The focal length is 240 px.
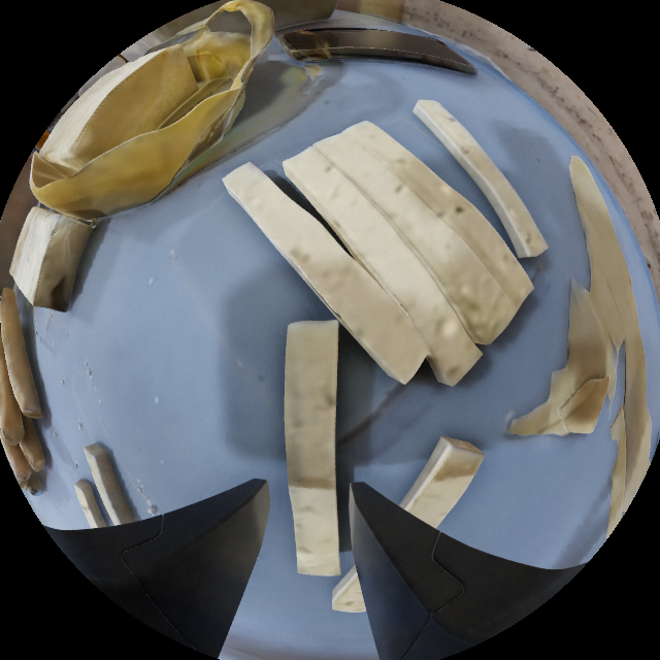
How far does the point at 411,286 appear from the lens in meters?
0.071

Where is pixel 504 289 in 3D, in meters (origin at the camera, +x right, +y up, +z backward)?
(0.064, 0.015, -0.071)

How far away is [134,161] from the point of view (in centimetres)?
6.6

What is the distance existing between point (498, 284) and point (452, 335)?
28 mm

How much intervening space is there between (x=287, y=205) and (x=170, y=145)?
73 millimetres

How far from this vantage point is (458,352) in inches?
2.80

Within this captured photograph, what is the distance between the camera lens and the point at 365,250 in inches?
2.85

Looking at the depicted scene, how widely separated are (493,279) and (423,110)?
0.101 meters

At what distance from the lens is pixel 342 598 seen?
58mm

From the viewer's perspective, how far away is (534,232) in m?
0.073

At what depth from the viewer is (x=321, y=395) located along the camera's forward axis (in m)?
0.069

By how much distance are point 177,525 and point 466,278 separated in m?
0.101

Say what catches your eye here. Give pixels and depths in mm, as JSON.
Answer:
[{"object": "cut dough sheet", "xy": [575, 407], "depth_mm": 72}, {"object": "yellow plastic bag", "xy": [114, 193], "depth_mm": 72}, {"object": "cut cheese stick", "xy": [321, 350], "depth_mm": 69}]

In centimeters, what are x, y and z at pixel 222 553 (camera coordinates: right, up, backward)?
(-2.0, -4.2, -2.7)

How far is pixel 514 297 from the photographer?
0.070 meters
